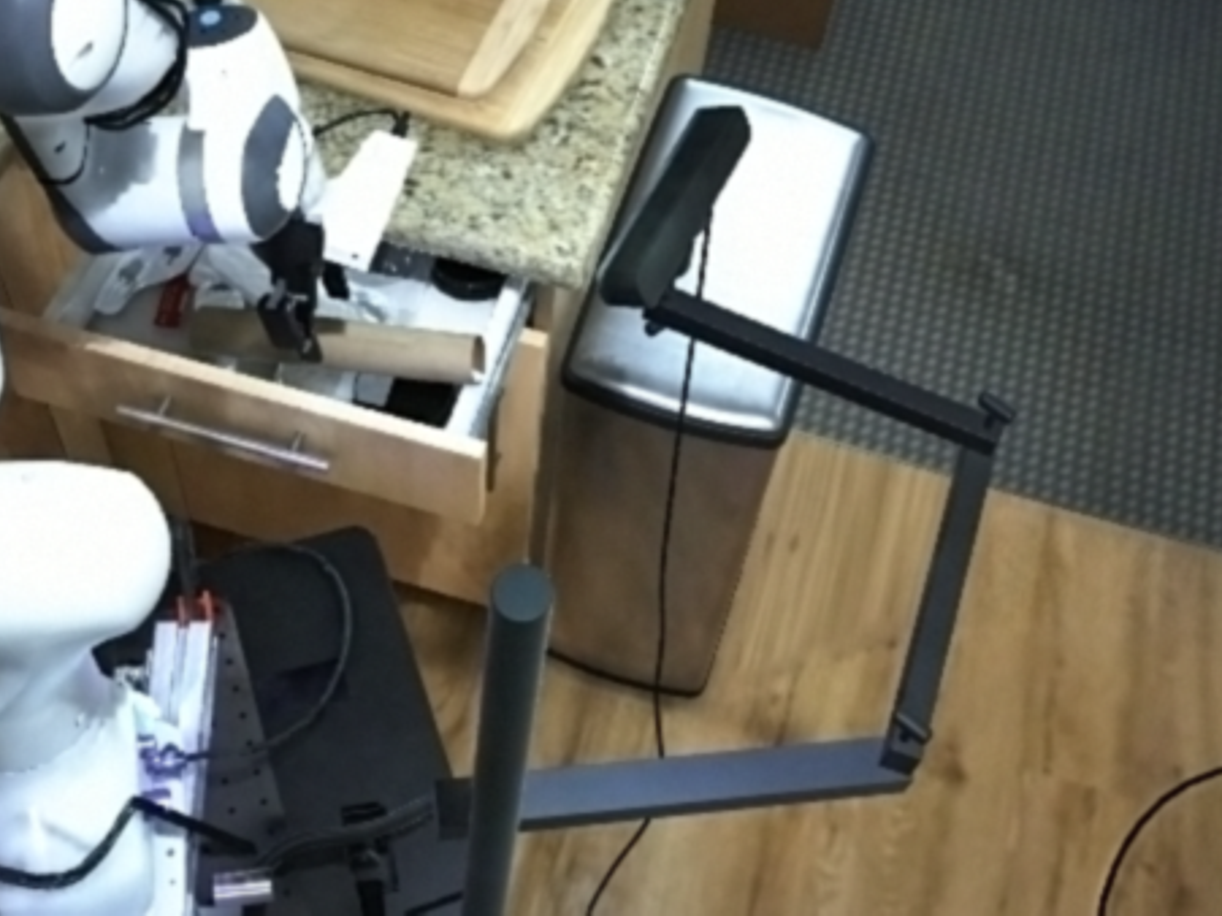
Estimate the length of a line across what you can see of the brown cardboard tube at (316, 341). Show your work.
Real size ≈ 27.9 cm
Edge pixels: (190, 327), (484, 360)
Size in the image = √((484 - 190)² + (360 - 327)²) = 296 px
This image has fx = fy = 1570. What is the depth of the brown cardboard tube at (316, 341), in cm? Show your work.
Distance from the camera = focal length · real size / size in the image = 1570 · 27.9 / 296 = 148.0 cm
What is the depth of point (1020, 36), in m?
2.927
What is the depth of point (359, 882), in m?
1.209
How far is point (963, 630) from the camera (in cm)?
221.6
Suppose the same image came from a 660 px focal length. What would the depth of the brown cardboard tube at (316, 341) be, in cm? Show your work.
Distance from the camera = focal length · real size / size in the image = 660 · 27.9 / 296 = 62.2 cm
